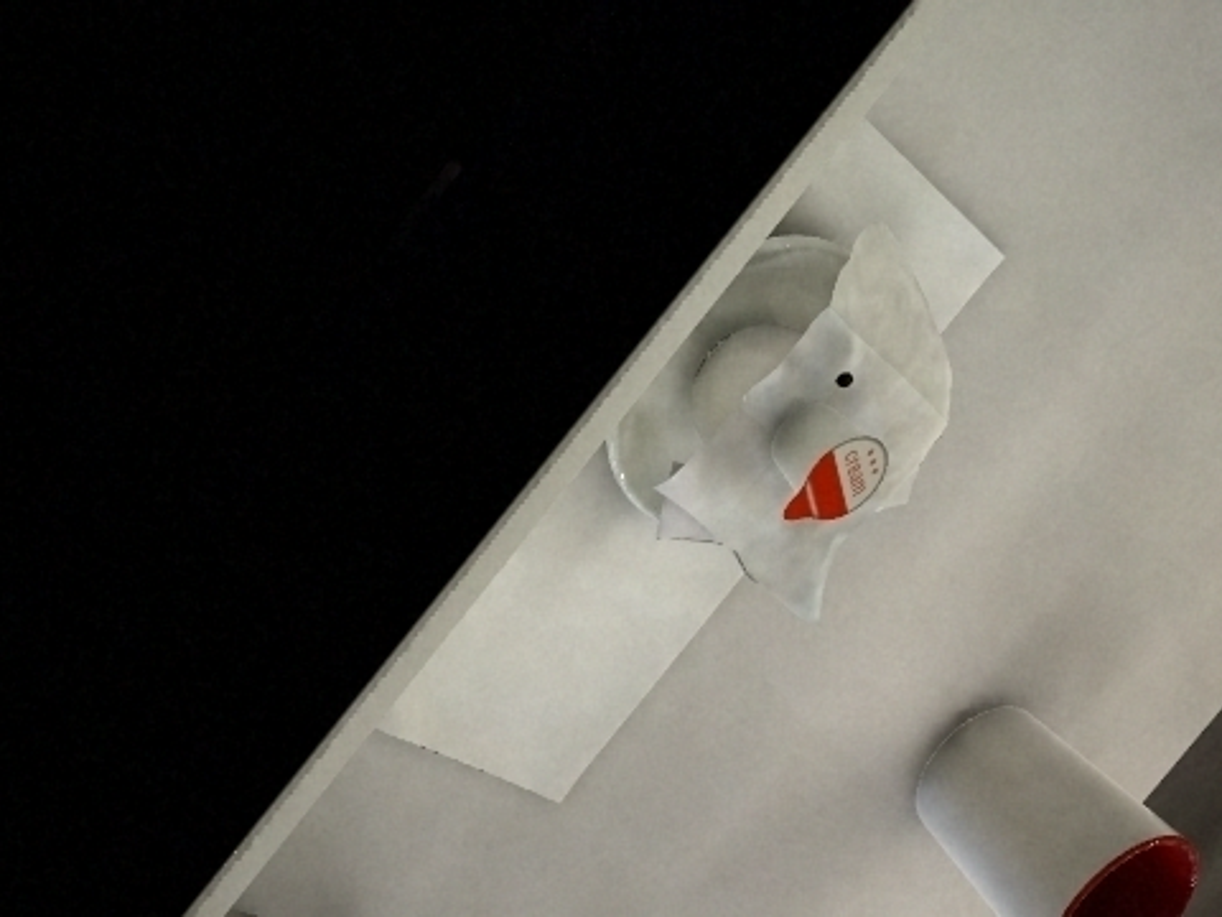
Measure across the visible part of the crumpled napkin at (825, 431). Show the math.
Physical size ≈ 11.8 cm
Edge pixels: (736, 557), (923, 294)
Size in pixels = √((923 - 736)² + (557 - 294)²) = 323 px
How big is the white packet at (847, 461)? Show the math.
Physical size ≈ 4.0 cm
Edge pixels: (773, 461), (888, 461)
Size in pixels = 888 - 773 = 115 px
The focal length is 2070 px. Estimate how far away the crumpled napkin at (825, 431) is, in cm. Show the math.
Depth = focal length · physical size / size in pixels = 2070 · 11.8 / 323 = 75.6 cm
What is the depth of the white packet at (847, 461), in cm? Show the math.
Depth = focal length · physical size / size in pixels = 2070 · 4.0 / 115 = 72.0 cm
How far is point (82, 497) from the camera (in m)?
0.73
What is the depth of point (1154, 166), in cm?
84.6
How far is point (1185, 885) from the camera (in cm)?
95.3
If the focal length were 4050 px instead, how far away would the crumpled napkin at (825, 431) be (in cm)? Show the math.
Depth = focal length · physical size / size in pixels = 4050 · 11.8 / 323 = 148.0 cm
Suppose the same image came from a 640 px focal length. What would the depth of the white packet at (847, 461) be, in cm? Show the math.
Depth = focal length · physical size / size in pixels = 640 · 4.0 / 115 = 22.3 cm
